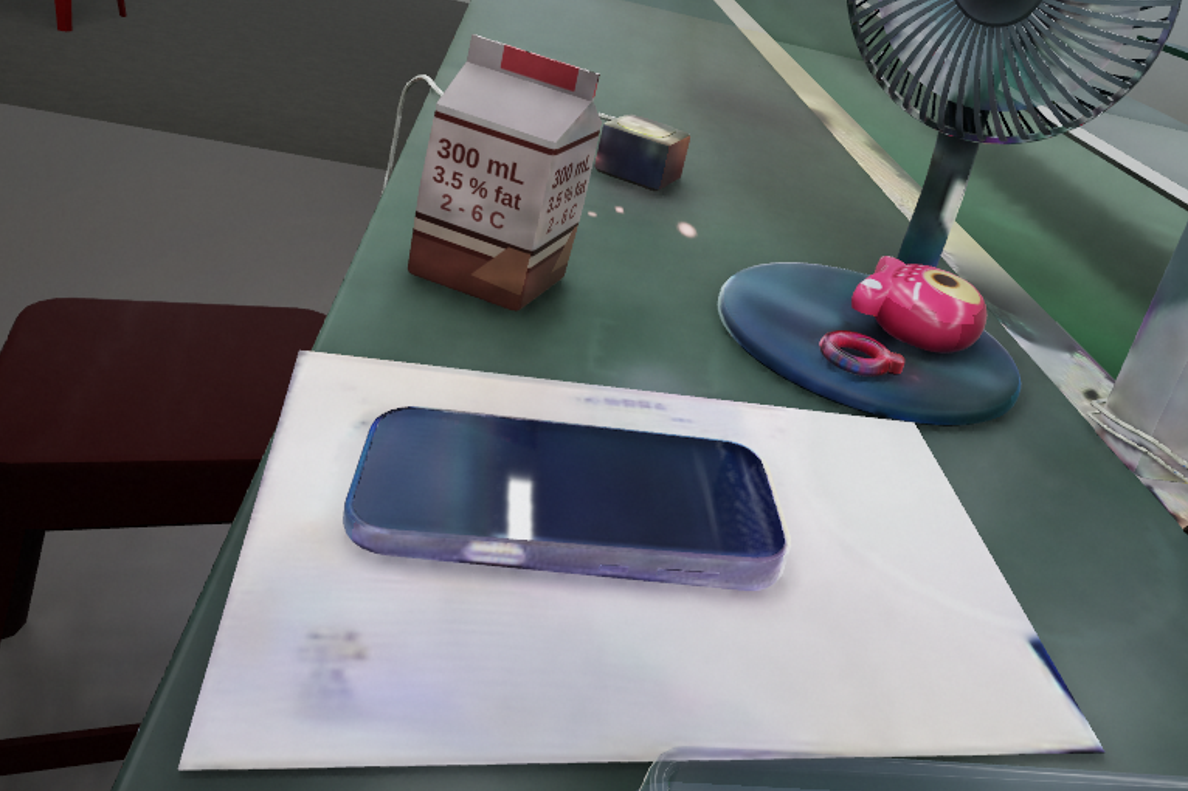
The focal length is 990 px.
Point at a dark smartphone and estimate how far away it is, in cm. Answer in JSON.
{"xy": [556, 498], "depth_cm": 35.7}
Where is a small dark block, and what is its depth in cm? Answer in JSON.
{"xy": [635, 149], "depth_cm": 73.8}
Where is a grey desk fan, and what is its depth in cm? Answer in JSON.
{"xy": [1053, 36], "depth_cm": 53.6}
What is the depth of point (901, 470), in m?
0.459
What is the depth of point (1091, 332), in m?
0.730
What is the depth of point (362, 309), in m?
0.475
